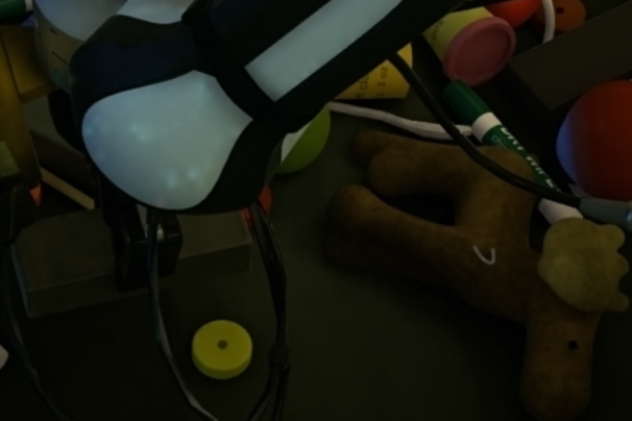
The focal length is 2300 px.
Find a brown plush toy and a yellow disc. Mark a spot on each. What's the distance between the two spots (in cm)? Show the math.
Brown plush toy: at (394, 243), depth ≈ 133.2 cm
Yellow disc: at (217, 343), depth ≈ 129.6 cm
Gap across the image ≈ 11.5 cm
Depth gap = 133.2 - 129.6 = 3.6 cm
Distance = √(gap across the image² + depth gap²) = √(11.5² + 3.6²) = 12.1 cm
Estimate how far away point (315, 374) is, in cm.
129.9
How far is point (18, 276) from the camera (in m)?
1.27
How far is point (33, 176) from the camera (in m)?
1.09
